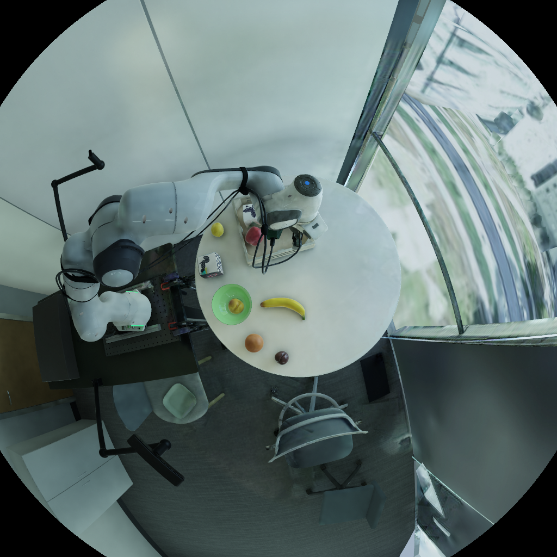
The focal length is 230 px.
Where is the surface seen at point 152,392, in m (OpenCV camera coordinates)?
(-0.950, 0.859, 1.367)

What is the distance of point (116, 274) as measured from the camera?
0.350 m

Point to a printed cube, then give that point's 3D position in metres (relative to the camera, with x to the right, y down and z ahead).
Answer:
[209, 261], at (-0.269, -0.066, 0.845)

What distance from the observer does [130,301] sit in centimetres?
73.3

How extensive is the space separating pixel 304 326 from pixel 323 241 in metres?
0.365

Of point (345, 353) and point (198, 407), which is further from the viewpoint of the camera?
point (198, 407)

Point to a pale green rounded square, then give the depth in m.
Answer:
[179,403], 1.355 m

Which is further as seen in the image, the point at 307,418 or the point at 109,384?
the point at 307,418

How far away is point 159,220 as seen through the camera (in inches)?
14.35

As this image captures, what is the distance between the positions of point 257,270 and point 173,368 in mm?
565

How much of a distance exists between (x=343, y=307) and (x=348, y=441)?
1.043 m

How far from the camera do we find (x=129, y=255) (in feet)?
1.172

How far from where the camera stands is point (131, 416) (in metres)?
1.120

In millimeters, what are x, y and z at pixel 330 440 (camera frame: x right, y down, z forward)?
(346, 1070, 1192)

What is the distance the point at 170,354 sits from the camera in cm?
86.6

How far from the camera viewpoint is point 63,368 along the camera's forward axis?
29.44 inches

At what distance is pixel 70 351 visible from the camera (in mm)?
826

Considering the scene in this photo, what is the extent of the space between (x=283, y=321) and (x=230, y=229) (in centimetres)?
45.4

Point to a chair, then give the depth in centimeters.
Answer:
(338,494), 118.4 centimeters

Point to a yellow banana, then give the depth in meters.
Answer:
(292,305), 0.854 meters
